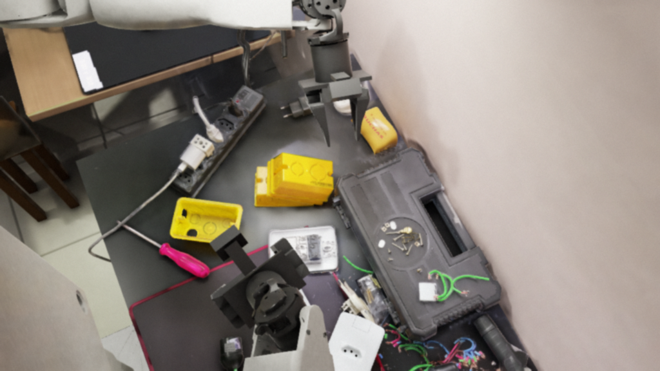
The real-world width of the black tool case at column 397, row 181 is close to 180mm.
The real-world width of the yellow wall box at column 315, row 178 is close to 76mm.
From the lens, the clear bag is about 1112mm away.
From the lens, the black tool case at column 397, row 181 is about 1139mm away.
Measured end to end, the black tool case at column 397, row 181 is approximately 301mm.
